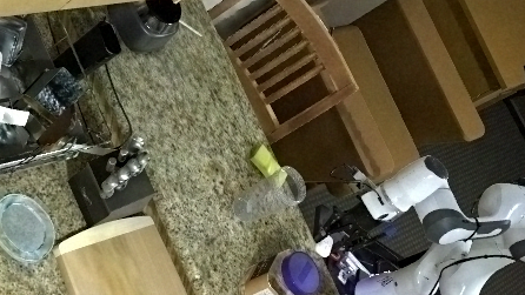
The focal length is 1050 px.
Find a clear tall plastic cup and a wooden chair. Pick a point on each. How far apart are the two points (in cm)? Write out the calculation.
Clear tall plastic cup: pixel (264, 200), depth: about 266.0 cm
Wooden chair: pixel (306, 25), depth: about 324.2 cm
Gap across the image: about 54.9 cm
Depth gap = 324.2 - 266.0 = 58.2 cm
Distance = sqrt(gap across the image^2 + depth gap^2) = sqrt(54.9^2 + 58.2^2) = 80.0 cm
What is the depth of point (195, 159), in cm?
272.1
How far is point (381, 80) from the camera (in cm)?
446.3
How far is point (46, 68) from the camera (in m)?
2.54
